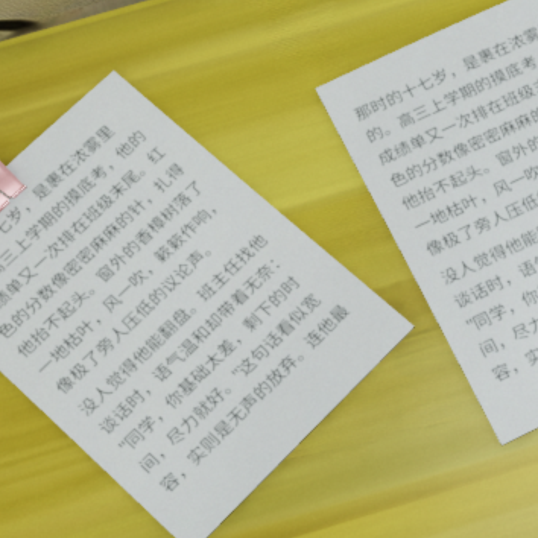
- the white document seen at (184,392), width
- Approximately 20.5 cm
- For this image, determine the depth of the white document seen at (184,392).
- Approximately 110.5 cm
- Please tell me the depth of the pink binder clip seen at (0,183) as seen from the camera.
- Approximately 115.7 cm
